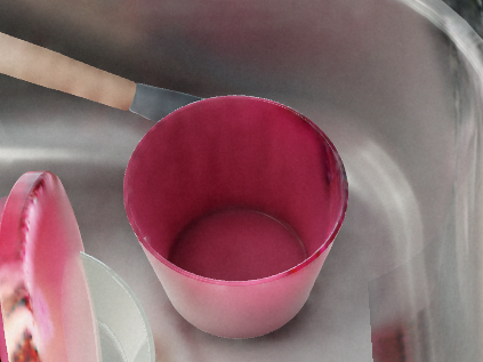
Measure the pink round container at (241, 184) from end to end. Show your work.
Physical span ≈ 10.3 cm
Edge pixels: (191, 102), (296, 313)
Span in pixels = √((296 - 191)² + (313 - 102)²) = 236 px
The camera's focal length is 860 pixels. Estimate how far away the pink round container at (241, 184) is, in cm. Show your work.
Distance = focal length · physical span / span in pixels = 860 · 10.3 / 236 = 37.5 cm
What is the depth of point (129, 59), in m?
0.415
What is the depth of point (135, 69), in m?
0.420
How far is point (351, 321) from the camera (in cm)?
40.0
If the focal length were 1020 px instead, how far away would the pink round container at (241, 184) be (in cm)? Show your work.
Distance = focal length · physical span / span in pixels = 1020 · 10.3 / 236 = 44.5 cm
